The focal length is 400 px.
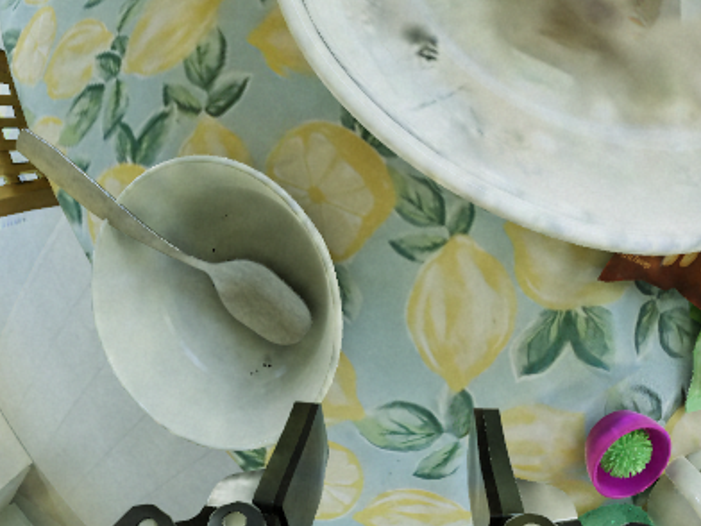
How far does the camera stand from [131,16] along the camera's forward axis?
241 millimetres

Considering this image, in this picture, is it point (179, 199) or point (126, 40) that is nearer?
point (179, 199)

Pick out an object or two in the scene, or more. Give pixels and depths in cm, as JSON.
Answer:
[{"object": "metal spoon", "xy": [249, 290], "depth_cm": 22.9}]

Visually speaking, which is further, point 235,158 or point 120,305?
point 235,158

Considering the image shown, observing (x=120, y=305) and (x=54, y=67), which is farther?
(x=54, y=67)

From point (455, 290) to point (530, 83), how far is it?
0.12 meters

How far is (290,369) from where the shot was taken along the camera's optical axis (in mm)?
226

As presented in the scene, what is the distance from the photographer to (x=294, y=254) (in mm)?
227

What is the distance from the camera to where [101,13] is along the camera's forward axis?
0.25m

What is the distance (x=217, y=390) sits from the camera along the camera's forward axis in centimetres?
22.8

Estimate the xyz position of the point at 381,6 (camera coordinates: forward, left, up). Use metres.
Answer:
(0.182, -0.010, 0.135)

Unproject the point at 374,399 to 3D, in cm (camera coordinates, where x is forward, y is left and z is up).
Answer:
(24.0, -1.4, -8.5)

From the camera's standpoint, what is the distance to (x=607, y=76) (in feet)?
0.58

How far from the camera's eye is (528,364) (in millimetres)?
219

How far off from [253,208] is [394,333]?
10.9 cm

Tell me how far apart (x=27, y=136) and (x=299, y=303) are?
0.18 metres

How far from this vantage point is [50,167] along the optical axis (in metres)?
0.17

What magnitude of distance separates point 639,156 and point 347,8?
0.549ft
